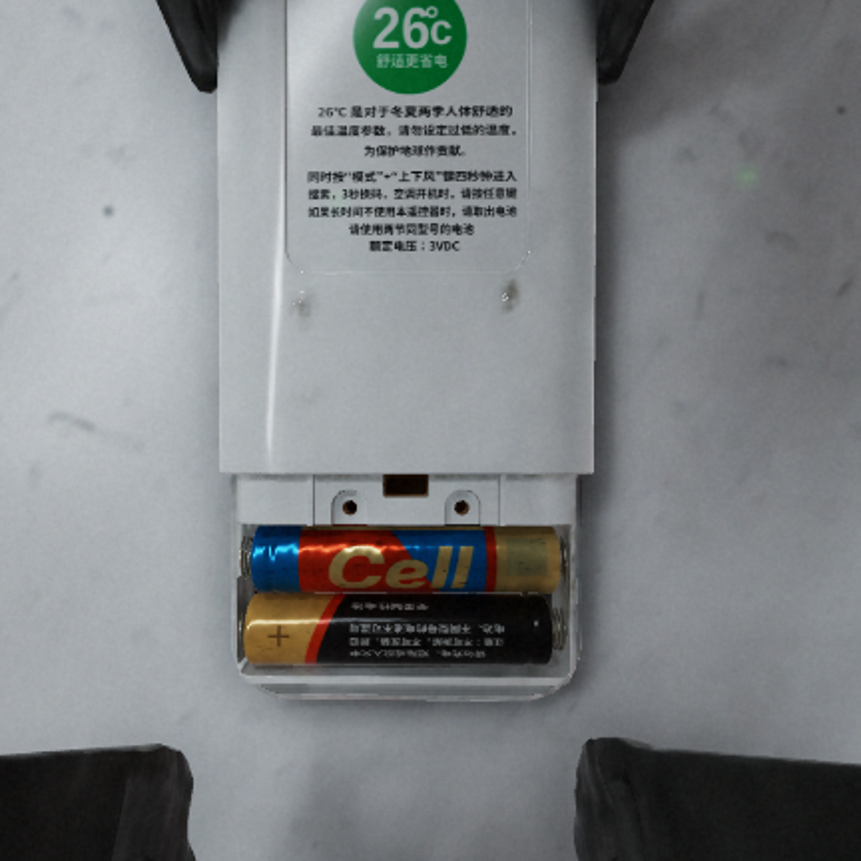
[INFO] the battery located at (x=325, y=628) measured length: 4.3 cm.
